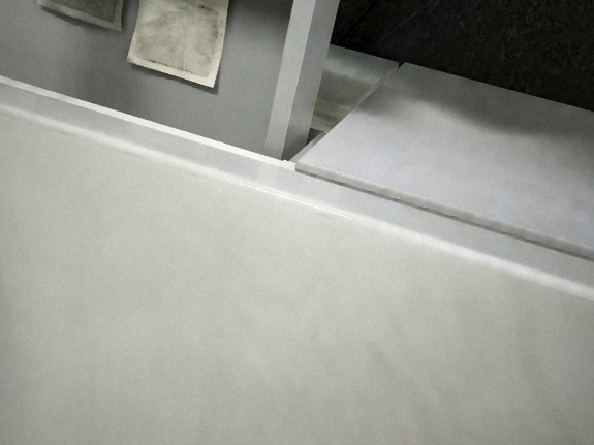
**Question:** Please compute the straight-line distance between the surface at (489,441) and the double tea bag at (187,34). Answer in m. Roughly is fine. Return JSON.
**Answer:** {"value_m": 0.35}

**Question:** In this picture, how far from the camera is the surface at (499,288) in m? Roughly is fine. Return JSON.
**Answer:** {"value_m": 0.23}

**Question:** What's the depth to the surface at (564,185) in m? Roughly is fine. Return JSON.
**Answer:** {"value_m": 0.38}

**Question:** What is the distance between the camera and the surface at (195,37) in m? Roughly is fine. Return JSON.
**Answer:** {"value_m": 0.42}

**Question:** Along the viewing direction, how far away is the double tea bag at (187,34) in m? Roughly is fine. Return JSON.
**Answer:** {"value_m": 0.42}

**Question:** What is the distance between the surface at (499,288) and the surface at (412,428), measured point to point in m? Roughly is fine. Return JSON.
**Answer:** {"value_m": 0.09}

**Question:** Along the viewing direction, how far away is the surface at (412,428) in m? Roughly is fine. Return JSON.
**Answer:** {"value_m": 0.27}

